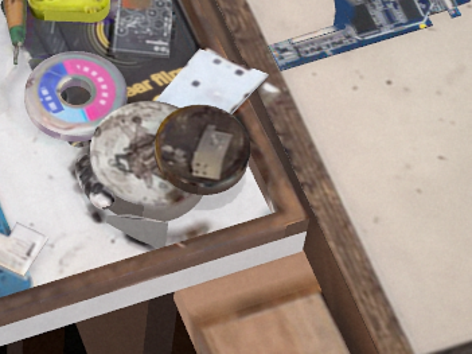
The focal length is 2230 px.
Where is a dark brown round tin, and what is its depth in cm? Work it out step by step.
Position in the image: (192, 152)
Edges: (154, 150), (250, 150)
Size in the image = 250 - 154 = 96 px
Physical size ≈ 5.2 cm
Distance = focal length · physical size / size in the image = 2230 · 5.2 / 96 = 120.8 cm
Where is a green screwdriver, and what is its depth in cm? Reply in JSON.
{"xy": [15, 27], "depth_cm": 127.8}
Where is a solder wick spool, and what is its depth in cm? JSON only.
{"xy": [50, 107], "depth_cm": 125.1}
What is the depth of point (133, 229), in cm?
121.0
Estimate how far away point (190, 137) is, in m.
1.217
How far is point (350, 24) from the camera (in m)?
1.298
